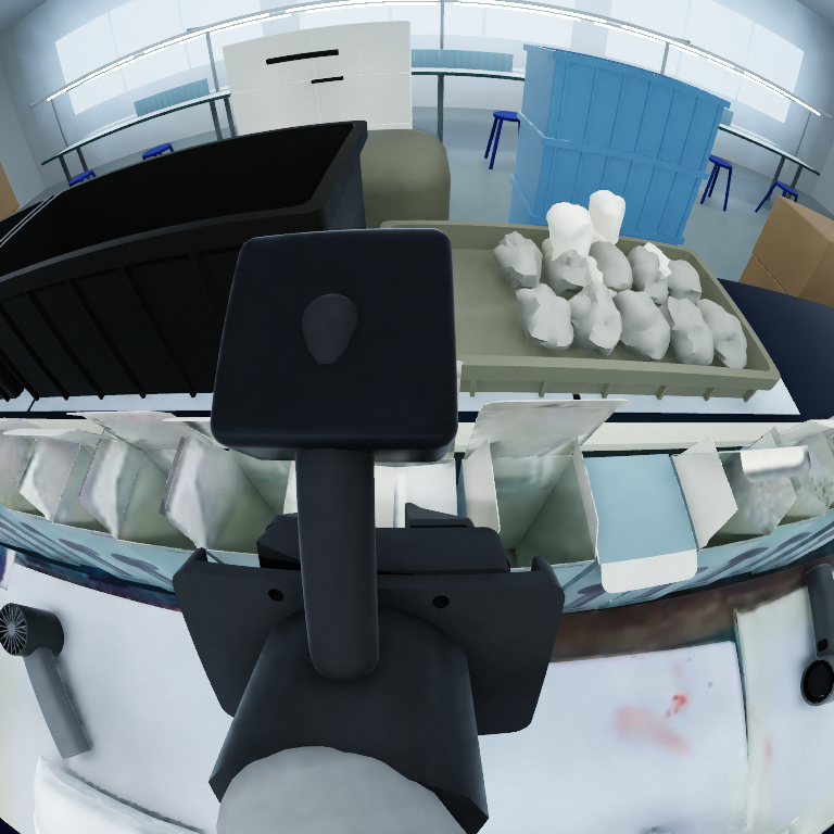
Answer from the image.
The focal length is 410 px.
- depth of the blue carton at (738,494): 23.4 centimetres
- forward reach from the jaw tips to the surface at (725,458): 4.9 centimetres
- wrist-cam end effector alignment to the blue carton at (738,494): right: 25.0 centimetres, down: 1.8 centimetres
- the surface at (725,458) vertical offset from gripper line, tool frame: up: 0.5 centimetres
